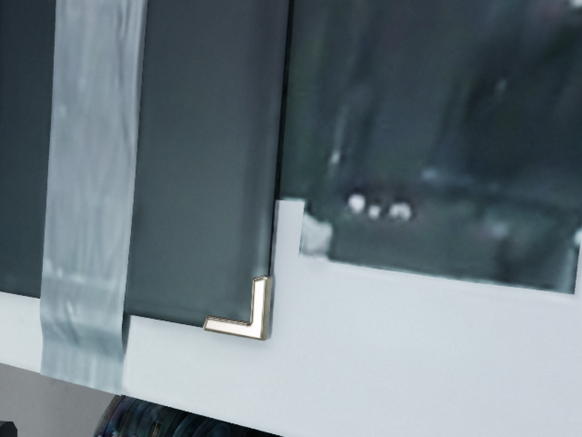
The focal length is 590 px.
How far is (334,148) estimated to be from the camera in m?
0.23

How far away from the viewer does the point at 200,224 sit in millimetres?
254

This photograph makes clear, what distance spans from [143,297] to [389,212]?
119 millimetres

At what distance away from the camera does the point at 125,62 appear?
260mm

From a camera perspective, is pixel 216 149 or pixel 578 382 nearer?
pixel 578 382

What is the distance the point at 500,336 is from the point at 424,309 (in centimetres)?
2.9

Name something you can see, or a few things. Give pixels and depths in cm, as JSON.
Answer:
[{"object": "black rectangular cover", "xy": [212, 263], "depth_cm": 25.3}]

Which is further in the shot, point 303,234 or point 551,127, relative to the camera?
point 303,234

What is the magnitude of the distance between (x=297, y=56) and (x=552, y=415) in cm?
16.6

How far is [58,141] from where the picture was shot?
27.7 centimetres

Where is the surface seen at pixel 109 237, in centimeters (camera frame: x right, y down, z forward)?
(-8.4, 0.9, 27.0)

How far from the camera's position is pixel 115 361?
0.28m

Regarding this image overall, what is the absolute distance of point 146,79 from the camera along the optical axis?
258 millimetres

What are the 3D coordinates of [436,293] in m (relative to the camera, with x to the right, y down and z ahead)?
(0.056, 0.029, 0.225)

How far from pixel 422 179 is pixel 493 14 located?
0.06m

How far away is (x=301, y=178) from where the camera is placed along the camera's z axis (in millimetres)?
240

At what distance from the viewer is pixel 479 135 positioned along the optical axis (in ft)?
0.70
